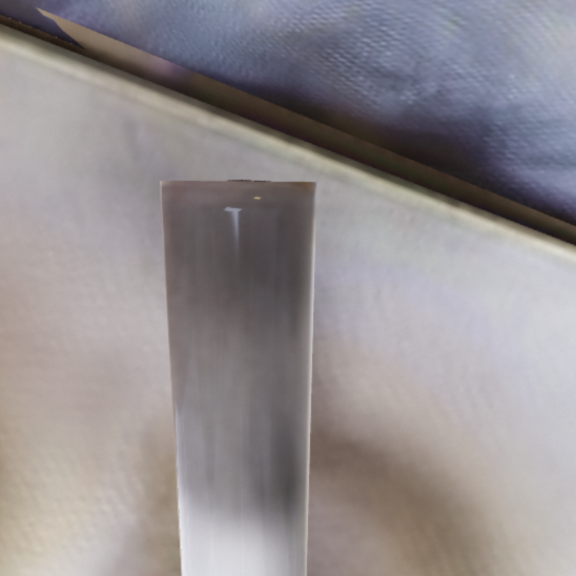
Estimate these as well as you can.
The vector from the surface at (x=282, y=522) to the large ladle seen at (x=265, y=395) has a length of 3.9 cm.
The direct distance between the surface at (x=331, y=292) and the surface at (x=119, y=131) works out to 11.5 cm.
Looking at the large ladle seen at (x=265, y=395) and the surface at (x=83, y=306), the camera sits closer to the large ladle seen at (x=265, y=395).
